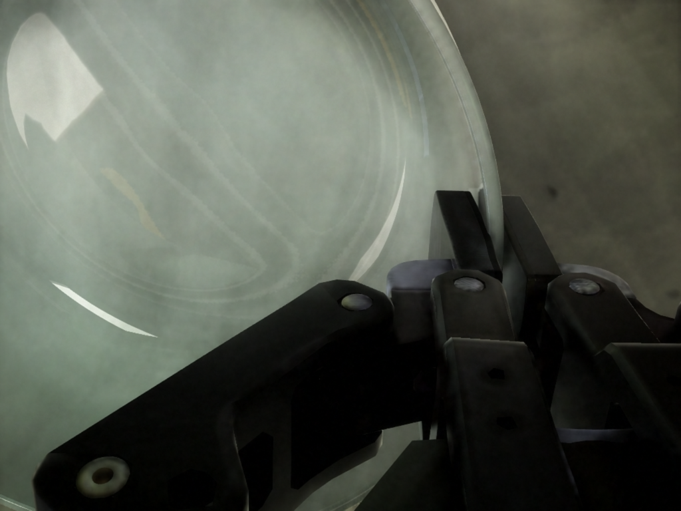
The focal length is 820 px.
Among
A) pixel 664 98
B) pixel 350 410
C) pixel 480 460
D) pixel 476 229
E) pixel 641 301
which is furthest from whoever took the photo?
pixel 641 301

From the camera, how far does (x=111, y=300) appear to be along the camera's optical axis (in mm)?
252

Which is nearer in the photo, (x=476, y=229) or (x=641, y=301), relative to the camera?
(x=476, y=229)

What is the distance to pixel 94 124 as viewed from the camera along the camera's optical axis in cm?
22.6

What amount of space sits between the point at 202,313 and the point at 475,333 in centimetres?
14.8

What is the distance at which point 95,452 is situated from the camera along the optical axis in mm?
90

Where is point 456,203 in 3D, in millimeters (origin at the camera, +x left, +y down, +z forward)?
(-23, -10, 162)

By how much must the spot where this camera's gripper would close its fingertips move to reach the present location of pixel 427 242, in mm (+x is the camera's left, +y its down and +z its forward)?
(5, 0, 37)

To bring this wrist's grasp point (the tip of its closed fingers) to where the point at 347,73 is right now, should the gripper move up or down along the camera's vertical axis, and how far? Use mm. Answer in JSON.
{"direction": "up", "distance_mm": 42}

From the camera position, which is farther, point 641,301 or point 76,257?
point 76,257

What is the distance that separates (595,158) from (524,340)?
0.081m

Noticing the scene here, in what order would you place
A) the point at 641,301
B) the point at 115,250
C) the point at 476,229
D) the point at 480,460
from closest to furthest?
1. the point at 480,460
2. the point at 476,229
3. the point at 641,301
4. the point at 115,250

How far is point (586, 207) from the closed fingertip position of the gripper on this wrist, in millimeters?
53

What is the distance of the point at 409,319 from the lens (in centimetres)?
12.8

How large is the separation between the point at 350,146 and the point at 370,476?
8.4cm

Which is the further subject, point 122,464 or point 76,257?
point 76,257

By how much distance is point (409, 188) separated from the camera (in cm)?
21.4

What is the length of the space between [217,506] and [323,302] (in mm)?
43

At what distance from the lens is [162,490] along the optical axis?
0.086m

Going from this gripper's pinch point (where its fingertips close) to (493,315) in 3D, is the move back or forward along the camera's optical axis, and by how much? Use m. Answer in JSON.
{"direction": "back", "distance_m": 0.054}

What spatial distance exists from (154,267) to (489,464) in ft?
0.579

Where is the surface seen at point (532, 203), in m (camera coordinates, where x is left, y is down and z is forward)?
(-0.050, -0.014, 0.215)

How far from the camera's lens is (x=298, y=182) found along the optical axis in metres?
0.222

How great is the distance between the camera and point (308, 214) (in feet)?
0.743

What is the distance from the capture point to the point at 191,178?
227mm

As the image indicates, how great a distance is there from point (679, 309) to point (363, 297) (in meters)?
0.048

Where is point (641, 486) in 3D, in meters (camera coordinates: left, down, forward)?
(-0.034, 0.026, 0.093)
